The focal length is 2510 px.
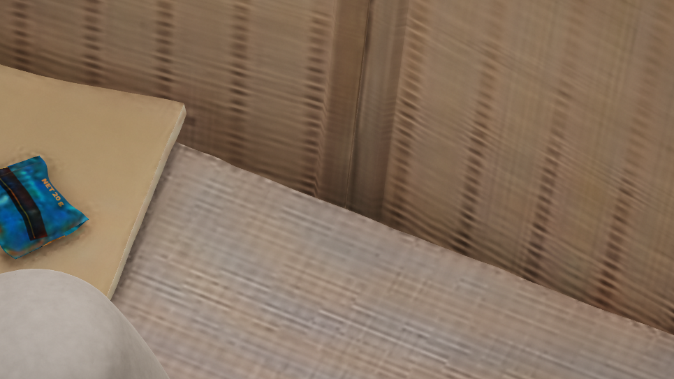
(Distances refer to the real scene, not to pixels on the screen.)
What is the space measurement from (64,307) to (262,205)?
91.0cm

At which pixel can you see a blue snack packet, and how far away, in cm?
(29, 224), 187.4 cm

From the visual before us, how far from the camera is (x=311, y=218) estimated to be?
193.4cm

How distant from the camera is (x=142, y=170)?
1.94 metres

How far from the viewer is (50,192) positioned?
74.66 inches

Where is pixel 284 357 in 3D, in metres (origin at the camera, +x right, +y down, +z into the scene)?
(-0.038, 0.123, 1.839)

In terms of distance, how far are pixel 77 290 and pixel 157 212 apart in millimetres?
887

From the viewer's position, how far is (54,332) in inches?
40.30

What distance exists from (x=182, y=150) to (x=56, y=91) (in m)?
0.11

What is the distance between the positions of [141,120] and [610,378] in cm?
42.7

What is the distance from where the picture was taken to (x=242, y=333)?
6.077 ft

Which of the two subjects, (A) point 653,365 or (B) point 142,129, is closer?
(A) point 653,365

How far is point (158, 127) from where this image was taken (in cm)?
197.4

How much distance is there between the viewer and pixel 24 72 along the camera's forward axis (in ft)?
6.59

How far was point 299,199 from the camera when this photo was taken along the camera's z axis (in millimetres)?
1947

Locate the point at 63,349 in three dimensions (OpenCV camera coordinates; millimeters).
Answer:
(-111, 65, 1021)

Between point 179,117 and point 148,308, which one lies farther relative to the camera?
point 179,117
